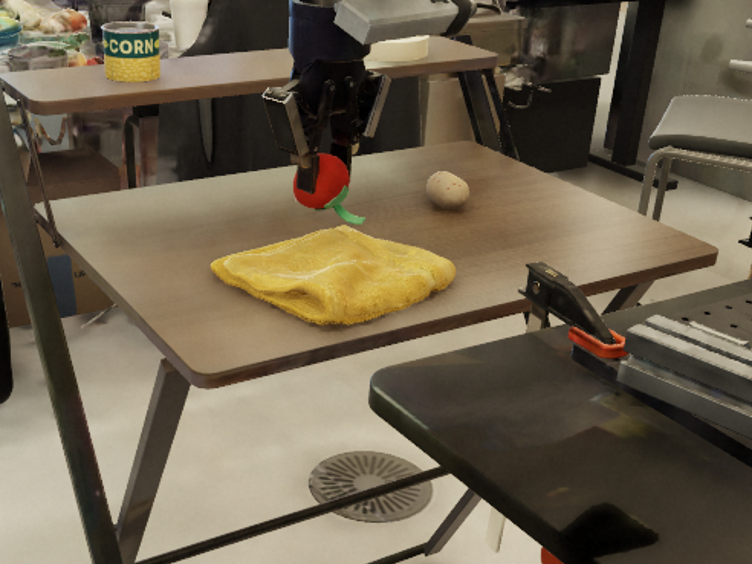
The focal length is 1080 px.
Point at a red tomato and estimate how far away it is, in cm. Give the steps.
Position in the image: (333, 190)
Opposite edges: (325, 209), (342, 162)
Apparent size = sqrt((342 - 325)^2 + (209 - 162)^2) = 50 px
Real size: about 4.7 cm
Distance = focal length * real size / apparent size = 1080 * 4.7 / 50 = 101.5 cm
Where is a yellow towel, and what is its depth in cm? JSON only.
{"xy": [321, 288], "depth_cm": 96.1}
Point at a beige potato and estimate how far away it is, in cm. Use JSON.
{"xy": [453, 196], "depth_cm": 124.2}
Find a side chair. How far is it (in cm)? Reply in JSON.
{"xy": [693, 115], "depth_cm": 266.7}
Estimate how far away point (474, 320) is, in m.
1.020
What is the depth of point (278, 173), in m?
1.355
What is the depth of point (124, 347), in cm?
244.2
